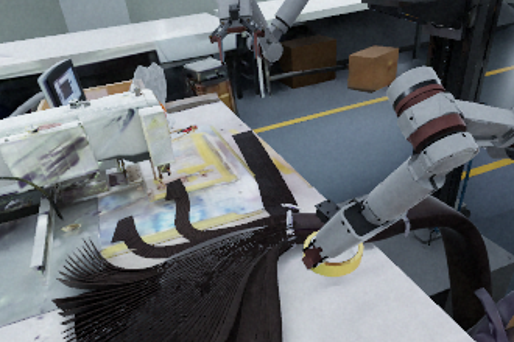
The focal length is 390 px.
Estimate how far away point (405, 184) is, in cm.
37.8
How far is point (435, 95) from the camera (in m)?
0.344
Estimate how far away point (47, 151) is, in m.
0.810
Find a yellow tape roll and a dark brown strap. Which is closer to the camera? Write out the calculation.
Yellow tape roll: pixel (327, 268), depth ≈ 60.8 cm
Dark brown strap: pixel (181, 193), depth ≈ 99.5 cm
Compare the depths: 60.8 < 99.5
Closer to the camera: yellow tape roll
